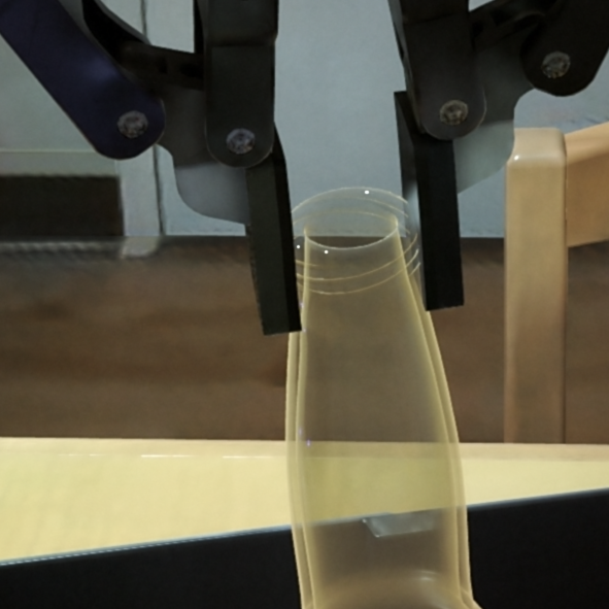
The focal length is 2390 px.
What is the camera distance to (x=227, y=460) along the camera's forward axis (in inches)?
46.33

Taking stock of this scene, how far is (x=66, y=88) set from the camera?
405 mm

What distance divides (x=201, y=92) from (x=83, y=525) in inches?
29.21

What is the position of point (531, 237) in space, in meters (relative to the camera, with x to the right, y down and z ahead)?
(0.118, -0.035, 1.239)

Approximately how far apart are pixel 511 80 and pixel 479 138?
0.041 ft

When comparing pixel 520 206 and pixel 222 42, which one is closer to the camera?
pixel 222 42

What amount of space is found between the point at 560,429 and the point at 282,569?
0.723 metres

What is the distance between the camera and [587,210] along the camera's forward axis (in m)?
1.237

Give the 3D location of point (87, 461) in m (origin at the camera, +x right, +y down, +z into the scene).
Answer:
(-0.107, 0.077, 1.180)

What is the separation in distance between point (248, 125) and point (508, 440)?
0.889 meters

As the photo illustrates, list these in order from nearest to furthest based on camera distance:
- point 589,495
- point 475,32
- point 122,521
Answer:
point 475,32 < point 589,495 < point 122,521

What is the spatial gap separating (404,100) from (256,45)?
0.138 ft

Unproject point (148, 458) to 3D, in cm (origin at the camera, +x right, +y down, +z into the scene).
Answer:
(-7.7, 7.6, 118.0)

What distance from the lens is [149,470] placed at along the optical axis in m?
1.172

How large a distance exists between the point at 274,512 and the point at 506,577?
561 mm

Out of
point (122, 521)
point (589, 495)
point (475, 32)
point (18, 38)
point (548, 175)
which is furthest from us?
point (548, 175)

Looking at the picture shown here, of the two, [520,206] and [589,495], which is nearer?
[589,495]

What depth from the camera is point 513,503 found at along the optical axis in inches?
22.58

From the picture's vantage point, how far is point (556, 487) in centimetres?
114.9

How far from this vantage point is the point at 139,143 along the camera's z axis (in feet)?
1.354

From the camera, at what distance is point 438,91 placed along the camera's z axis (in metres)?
0.415

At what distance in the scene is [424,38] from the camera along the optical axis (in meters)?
0.409

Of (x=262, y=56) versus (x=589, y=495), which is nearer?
(x=262, y=56)
